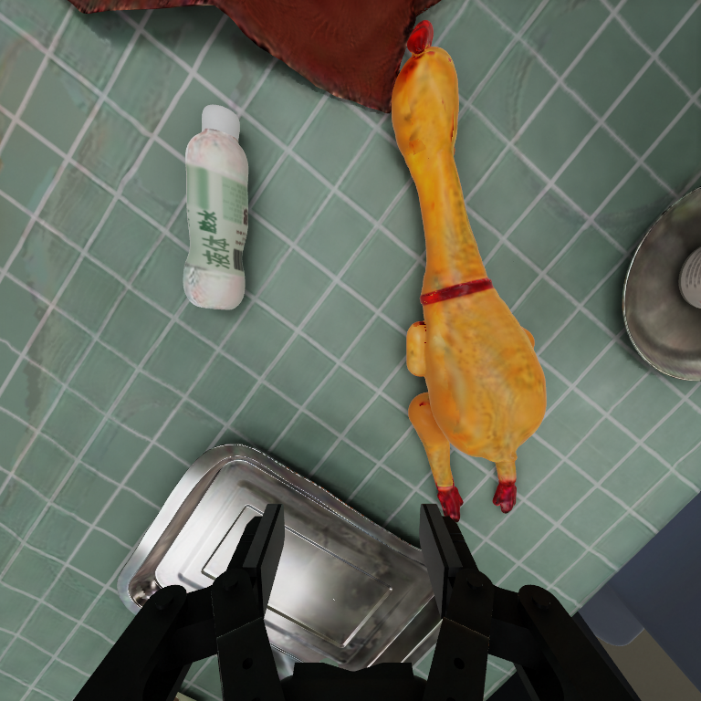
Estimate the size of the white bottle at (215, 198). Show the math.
Actual size ≈ 10.4 cm
Endpoints: (214, 309), (217, 130)
Apparent size = √((217 - 214)² + (309 - 130)²) = 179 px
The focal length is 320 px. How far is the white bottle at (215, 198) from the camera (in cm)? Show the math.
Depth = focal length · actual size / apparent size = 320 · 10.4 / 179 = 18.6 cm
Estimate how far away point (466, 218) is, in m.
0.198
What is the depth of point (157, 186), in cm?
22.2
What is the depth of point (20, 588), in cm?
28.1
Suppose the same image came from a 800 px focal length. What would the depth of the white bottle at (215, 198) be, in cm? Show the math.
Depth = focal length · actual size / apparent size = 800 · 10.4 / 179 = 46.5 cm
